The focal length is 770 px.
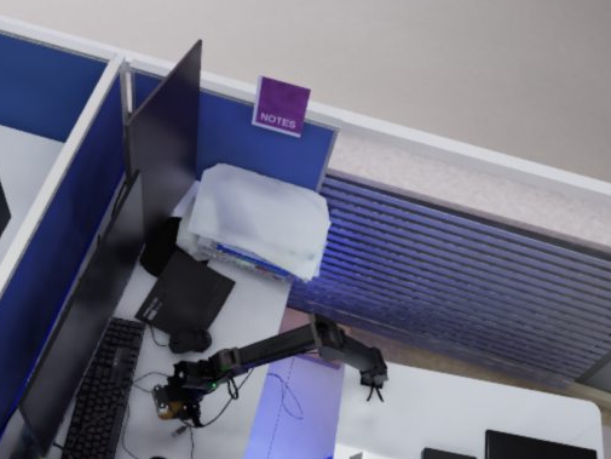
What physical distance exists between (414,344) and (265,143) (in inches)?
47.40

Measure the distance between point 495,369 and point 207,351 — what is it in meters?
1.349

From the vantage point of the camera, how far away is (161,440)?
1.986 m

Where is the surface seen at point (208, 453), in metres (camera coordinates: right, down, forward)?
(-0.250, 0.577, 1.988)

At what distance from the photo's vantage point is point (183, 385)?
5.911 ft

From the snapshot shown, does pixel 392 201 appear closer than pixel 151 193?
No

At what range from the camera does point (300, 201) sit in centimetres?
228.3

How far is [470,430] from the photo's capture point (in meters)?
2.120

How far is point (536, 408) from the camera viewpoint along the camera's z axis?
85.65 inches

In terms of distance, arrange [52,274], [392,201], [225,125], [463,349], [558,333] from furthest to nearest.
[463,349] → [558,333] → [392,201] → [225,125] → [52,274]

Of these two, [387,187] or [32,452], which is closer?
[32,452]

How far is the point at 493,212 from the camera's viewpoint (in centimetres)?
227.7

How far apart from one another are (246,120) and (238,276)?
1.535 feet

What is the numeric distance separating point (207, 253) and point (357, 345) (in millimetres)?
568

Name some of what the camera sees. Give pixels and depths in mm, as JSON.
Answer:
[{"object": "black monitor", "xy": [172, 119], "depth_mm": 1953}]

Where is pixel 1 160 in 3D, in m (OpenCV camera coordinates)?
(-0.949, -0.215, 2.350)

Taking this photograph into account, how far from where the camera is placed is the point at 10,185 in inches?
90.86

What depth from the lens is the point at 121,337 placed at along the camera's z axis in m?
2.065
